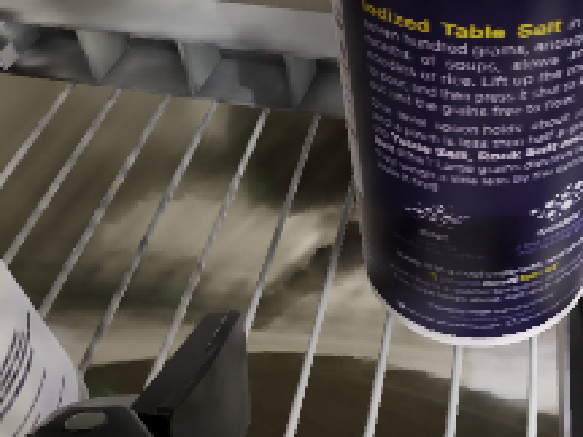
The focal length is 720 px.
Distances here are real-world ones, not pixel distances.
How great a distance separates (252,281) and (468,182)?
1.449 feet

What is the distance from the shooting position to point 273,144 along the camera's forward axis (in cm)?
49.2

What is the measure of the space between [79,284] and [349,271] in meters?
0.25

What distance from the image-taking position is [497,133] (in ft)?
0.57

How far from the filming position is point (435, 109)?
0.17 metres

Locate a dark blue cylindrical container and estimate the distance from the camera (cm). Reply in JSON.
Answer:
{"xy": [449, 168], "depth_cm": 18.5}

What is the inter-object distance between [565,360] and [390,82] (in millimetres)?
129

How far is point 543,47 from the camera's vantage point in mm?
154

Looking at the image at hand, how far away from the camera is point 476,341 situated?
0.779 feet

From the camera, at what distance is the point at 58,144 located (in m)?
0.54

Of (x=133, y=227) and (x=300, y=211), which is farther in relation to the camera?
(x=133, y=227)

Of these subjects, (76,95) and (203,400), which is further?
(76,95)

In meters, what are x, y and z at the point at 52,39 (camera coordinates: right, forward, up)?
(-0.122, 0.408, 0.094)

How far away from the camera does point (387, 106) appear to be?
0.18m

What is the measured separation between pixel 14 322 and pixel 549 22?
0.502 ft

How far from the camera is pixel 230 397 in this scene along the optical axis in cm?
12.1

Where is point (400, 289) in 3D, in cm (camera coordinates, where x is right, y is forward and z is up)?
(3.6, 23.7, -2.4)

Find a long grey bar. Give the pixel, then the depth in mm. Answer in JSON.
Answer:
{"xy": [265, 74], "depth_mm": 364}

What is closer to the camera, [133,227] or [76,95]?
[76,95]
